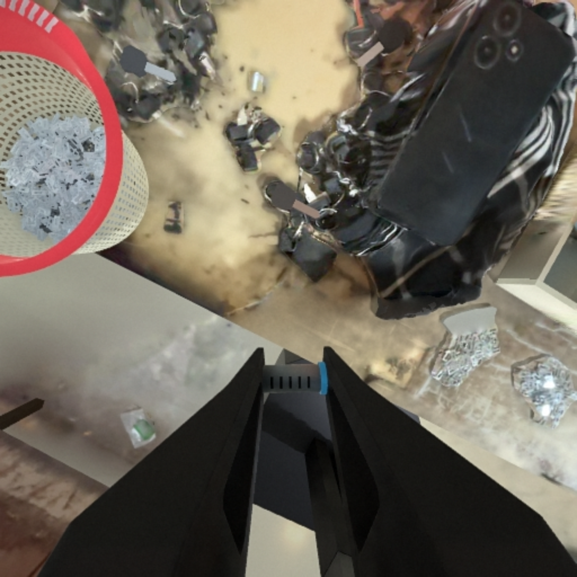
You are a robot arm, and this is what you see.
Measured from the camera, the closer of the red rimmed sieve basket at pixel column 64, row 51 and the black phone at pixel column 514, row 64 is the red rimmed sieve basket.
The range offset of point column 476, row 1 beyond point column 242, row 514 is 94 mm.
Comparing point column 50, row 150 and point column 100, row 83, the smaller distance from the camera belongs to point column 100, row 83.
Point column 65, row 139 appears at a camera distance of 185 mm.
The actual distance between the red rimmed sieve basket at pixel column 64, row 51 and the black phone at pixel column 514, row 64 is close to 292 mm.
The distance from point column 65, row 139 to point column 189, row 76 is 116 mm.
